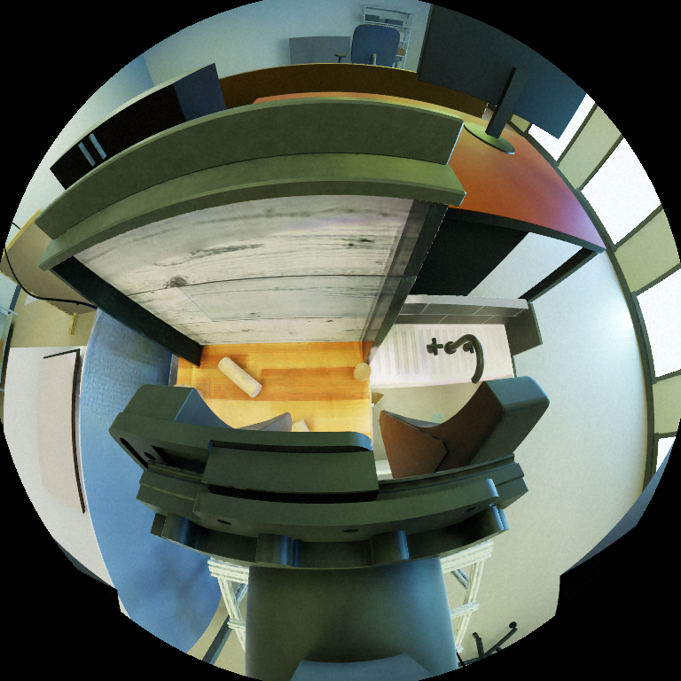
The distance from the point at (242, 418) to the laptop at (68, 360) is 380mm.
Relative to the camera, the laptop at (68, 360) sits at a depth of 237mm.
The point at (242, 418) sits 403mm from the camera.
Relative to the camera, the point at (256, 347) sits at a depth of 444mm.
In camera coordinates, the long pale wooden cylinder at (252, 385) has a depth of 394mm.
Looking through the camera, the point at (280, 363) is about 436mm away.
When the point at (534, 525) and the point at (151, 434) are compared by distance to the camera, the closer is the point at (151, 434).
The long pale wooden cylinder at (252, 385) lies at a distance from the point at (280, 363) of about 70mm.
